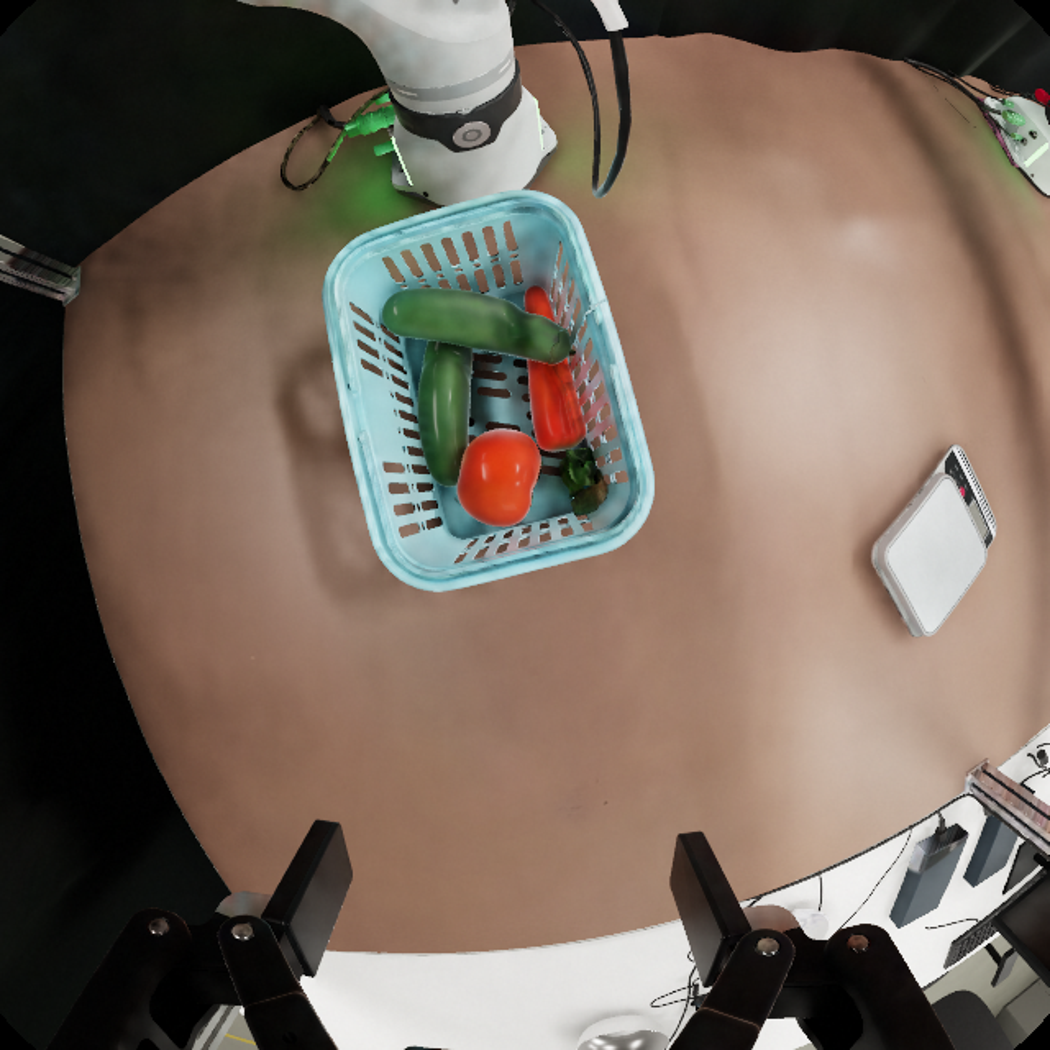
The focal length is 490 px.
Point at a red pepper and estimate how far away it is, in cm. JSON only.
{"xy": [552, 419], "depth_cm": 42.1}
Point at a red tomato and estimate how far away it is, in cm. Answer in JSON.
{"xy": [501, 478], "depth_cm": 38.3}
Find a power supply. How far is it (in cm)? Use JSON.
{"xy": [922, 876], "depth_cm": 45.0}
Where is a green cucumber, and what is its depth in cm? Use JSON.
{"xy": [497, 327], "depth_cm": 39.0}
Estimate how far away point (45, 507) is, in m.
0.45
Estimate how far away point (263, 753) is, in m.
0.52
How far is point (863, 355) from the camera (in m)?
0.45
